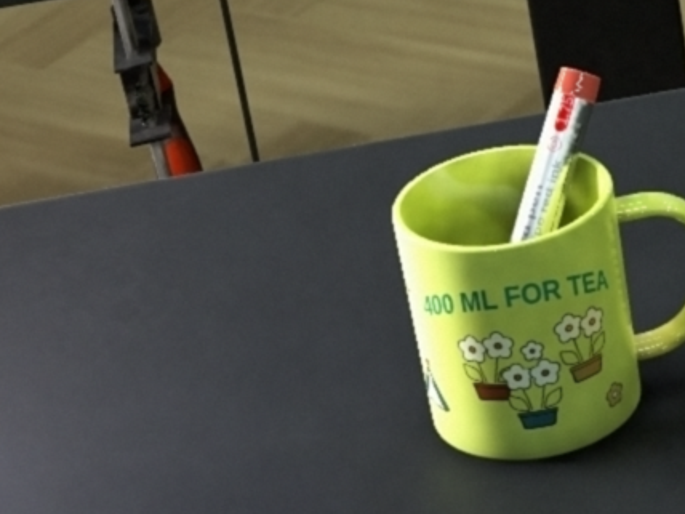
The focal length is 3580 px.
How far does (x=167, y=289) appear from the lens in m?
1.569

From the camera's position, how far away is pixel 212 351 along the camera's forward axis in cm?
151.3

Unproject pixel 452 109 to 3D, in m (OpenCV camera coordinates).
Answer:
(0.103, -0.138, 3.369)

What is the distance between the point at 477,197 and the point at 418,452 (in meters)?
0.103

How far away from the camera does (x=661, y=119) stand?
1630 millimetres

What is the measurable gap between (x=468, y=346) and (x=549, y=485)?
0.062 m

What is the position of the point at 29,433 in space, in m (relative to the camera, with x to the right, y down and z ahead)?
(-0.128, 0.072, 1.480)

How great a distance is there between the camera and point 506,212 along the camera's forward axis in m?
1.426

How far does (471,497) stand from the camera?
137.6cm

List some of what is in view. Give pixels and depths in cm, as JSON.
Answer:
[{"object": "yellow green mug", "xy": [528, 337], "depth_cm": 136.3}, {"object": "marker", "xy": [552, 175], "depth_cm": 139.1}]

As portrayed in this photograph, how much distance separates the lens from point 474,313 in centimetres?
136.2

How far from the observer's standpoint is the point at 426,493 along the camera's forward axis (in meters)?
1.384

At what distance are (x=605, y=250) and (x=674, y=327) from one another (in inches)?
2.60

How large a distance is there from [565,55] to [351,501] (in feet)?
1.807

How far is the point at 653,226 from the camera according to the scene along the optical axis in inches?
60.69
